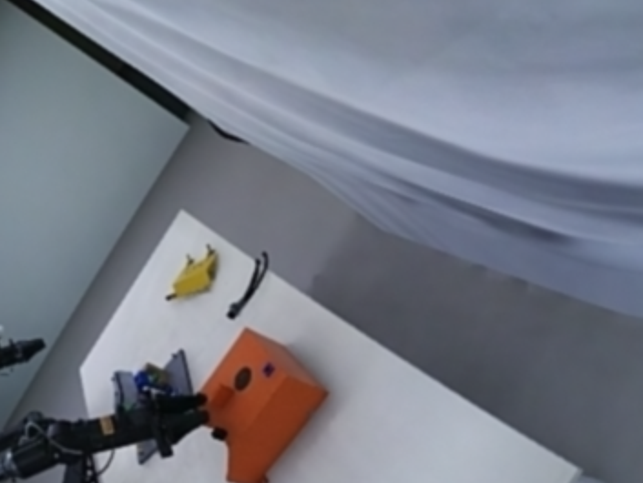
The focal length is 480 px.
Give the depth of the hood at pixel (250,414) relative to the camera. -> 69 cm
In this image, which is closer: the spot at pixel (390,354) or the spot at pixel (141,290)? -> the spot at pixel (390,354)
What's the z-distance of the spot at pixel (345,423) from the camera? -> 69 cm
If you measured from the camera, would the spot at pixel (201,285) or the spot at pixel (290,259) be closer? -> the spot at pixel (201,285)
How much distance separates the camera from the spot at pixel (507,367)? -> 132 cm
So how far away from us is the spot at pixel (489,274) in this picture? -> 152 cm
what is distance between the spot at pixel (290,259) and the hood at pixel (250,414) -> 168 cm
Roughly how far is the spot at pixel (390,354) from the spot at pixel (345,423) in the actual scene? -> 12 cm
